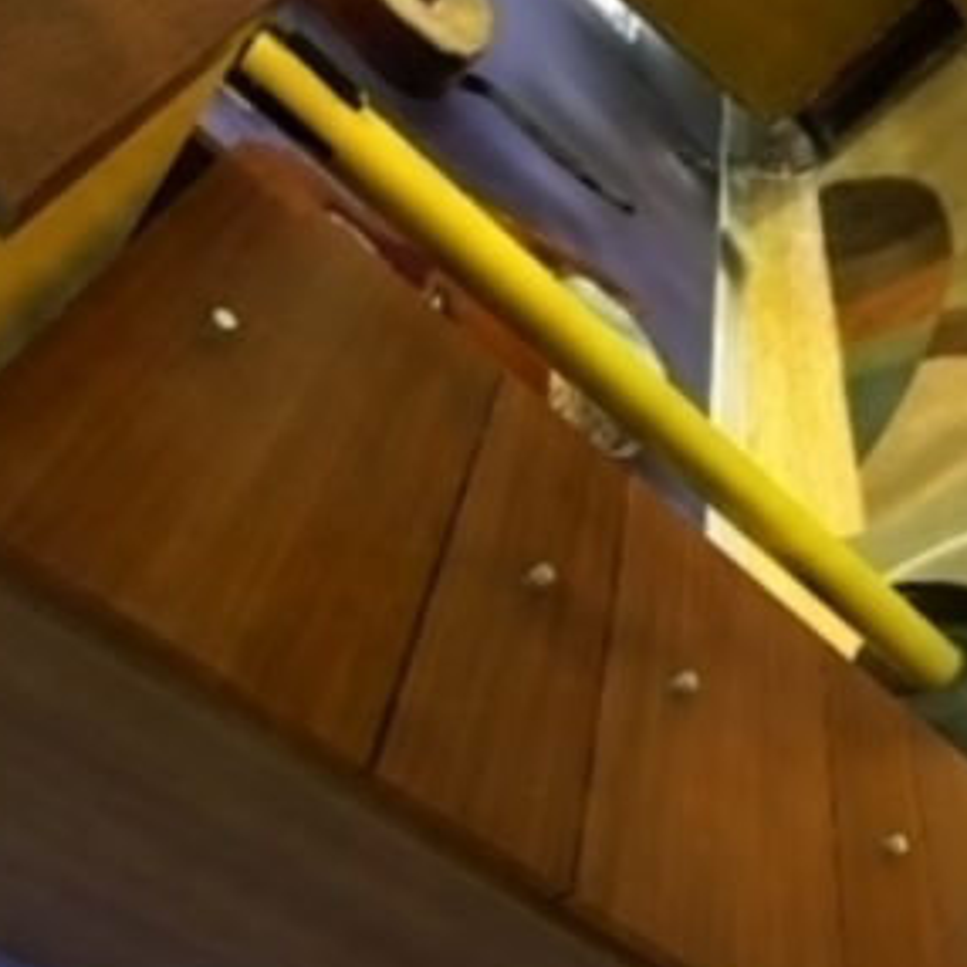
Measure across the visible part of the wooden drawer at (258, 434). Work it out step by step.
Physical size ≈ 22.3 cm
Endpoints: (59, 311), (439, 546)
Size in pixels = √((439 - 59)² + (546 - 311)²) = 447 px
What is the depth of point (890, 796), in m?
0.757
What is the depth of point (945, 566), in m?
1.120
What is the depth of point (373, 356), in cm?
59.4
